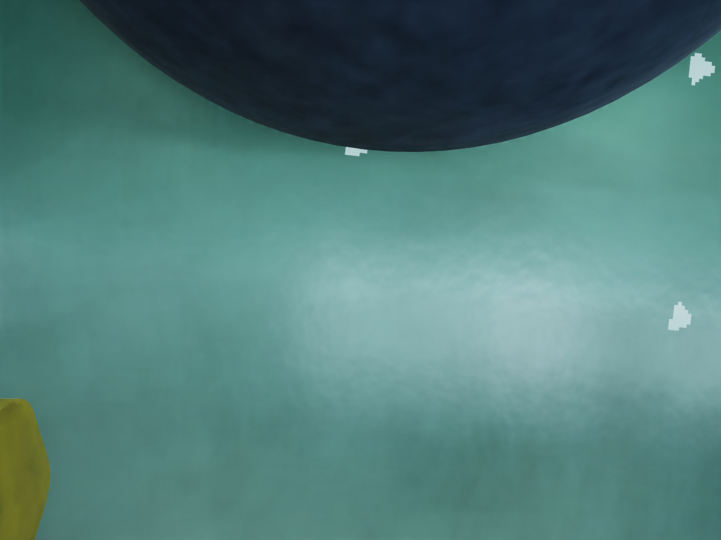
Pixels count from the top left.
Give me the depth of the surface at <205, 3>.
Roughly 3.2 inches from the viewpoint.
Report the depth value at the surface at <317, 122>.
Close to 3.9 inches.
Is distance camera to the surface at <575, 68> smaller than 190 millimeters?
Yes
